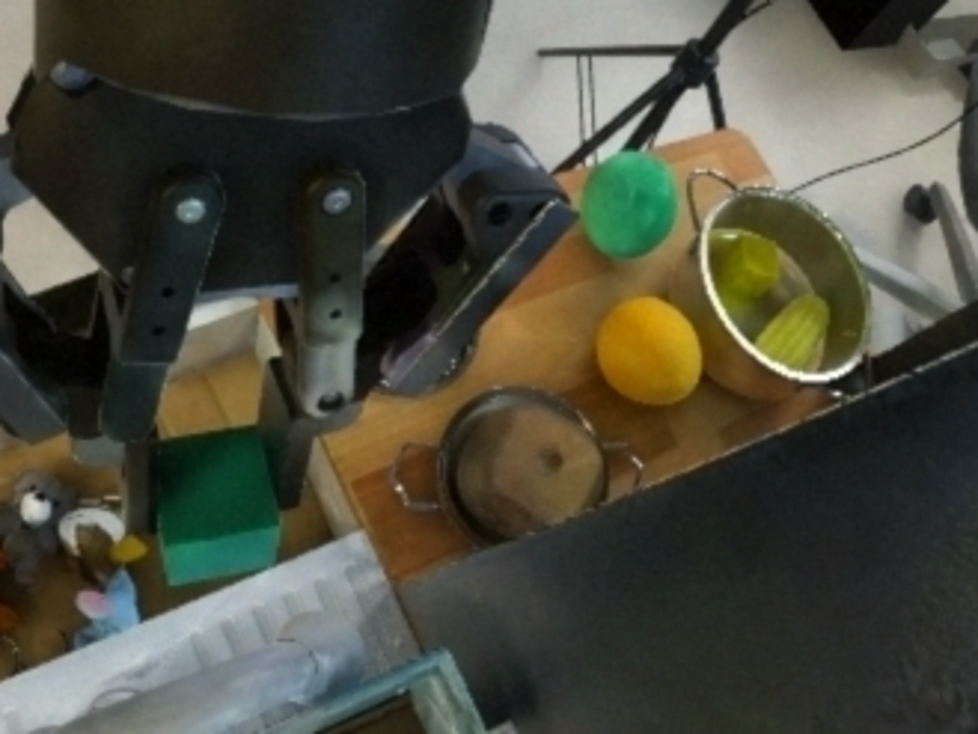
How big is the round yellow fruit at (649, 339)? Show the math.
Actual size: about 6.2 cm
Opposite edges: (649, 297), (649, 403)
Apparent size = 403 - 297 = 106 px
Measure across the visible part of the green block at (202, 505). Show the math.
Actual size: about 2.9 cm
Opposite edges: (157, 514), (273, 492)
Apparent size = sqrt((273 - 157)^2 + (514 - 492)^2) = 118 px
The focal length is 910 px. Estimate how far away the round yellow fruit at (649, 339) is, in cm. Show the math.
Depth = focal length * actual size / apparent size = 910 * 6.2 / 106 = 53.2 cm
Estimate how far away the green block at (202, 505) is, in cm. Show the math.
Depth = focal length * actual size / apparent size = 910 * 2.9 / 118 = 22.4 cm
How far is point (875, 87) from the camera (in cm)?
145.9
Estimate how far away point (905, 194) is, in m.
1.38
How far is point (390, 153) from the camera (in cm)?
15.7
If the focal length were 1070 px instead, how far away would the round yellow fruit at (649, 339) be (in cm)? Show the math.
Depth = focal length * actual size / apparent size = 1070 * 6.2 / 106 = 62.6 cm
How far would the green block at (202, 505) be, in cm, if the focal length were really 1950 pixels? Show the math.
Depth = focal length * actual size / apparent size = 1950 * 2.9 / 118 = 47.9 cm
